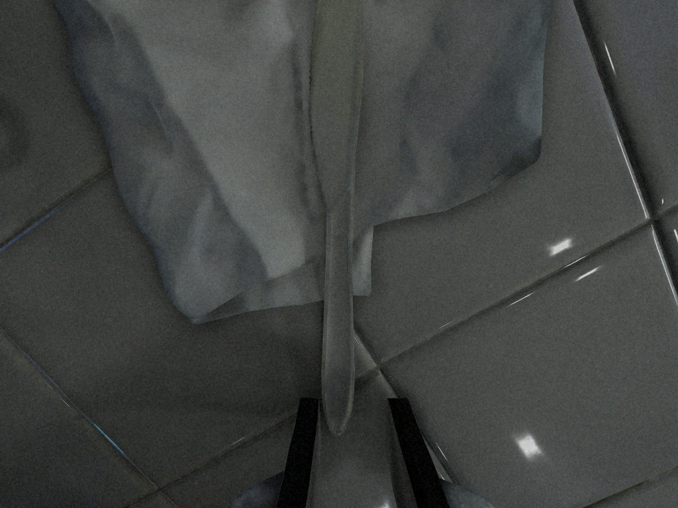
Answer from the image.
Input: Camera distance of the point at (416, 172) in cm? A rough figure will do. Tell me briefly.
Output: The point at (416, 172) lies at roughly 8 cm from the camera.
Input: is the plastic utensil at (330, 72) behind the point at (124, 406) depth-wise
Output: No
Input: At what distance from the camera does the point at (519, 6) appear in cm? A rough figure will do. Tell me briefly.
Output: The distance between the lens and the point at (519, 6) is 7 cm.
